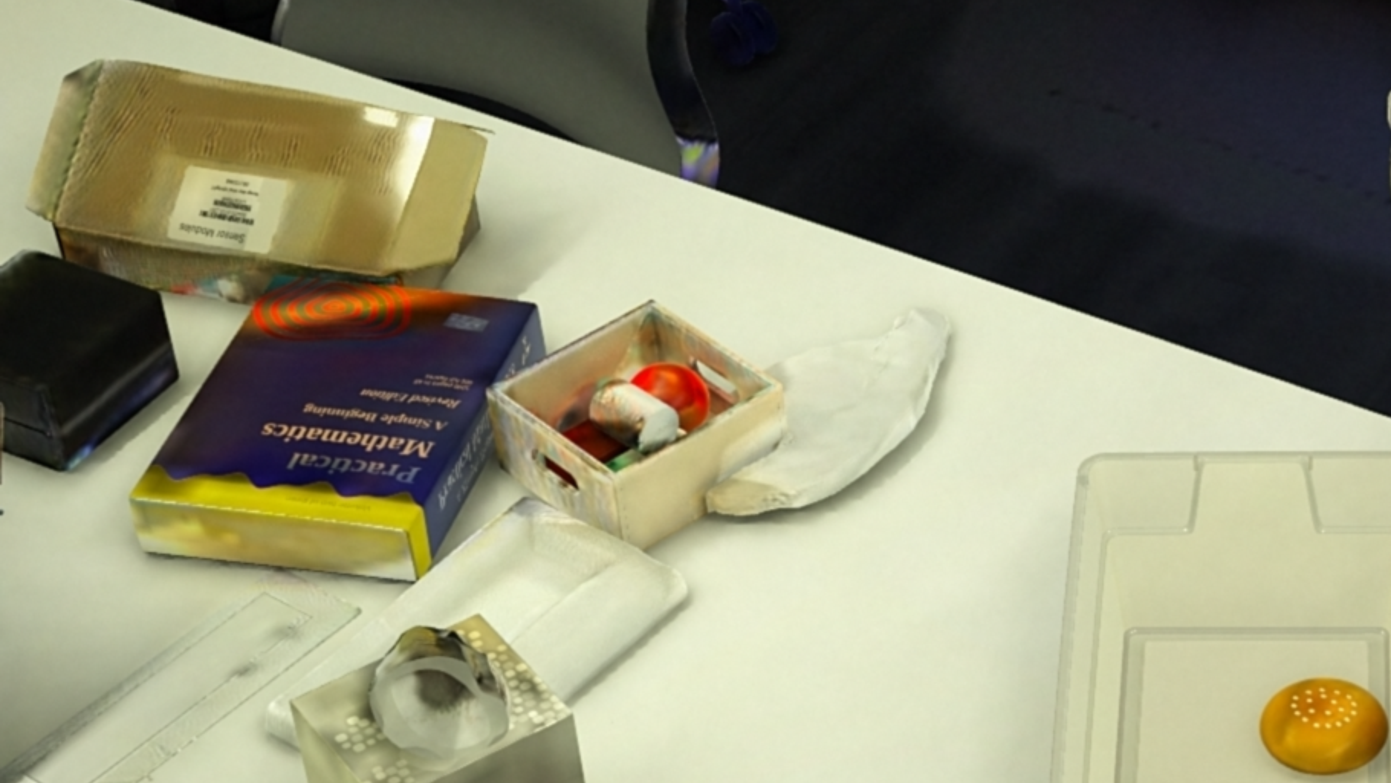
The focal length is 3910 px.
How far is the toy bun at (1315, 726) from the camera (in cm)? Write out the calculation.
Real span ~ 7.2 cm
Edge pixels: (1259, 726), (1389, 726)
Span in the image = 1389 - 1259 = 130 px
Depth = focal length * real span / span in the image = 3910 * 7.2 / 130 = 216.6 cm
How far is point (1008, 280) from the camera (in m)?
3.873
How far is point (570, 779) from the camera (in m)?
2.085
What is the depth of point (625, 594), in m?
2.301
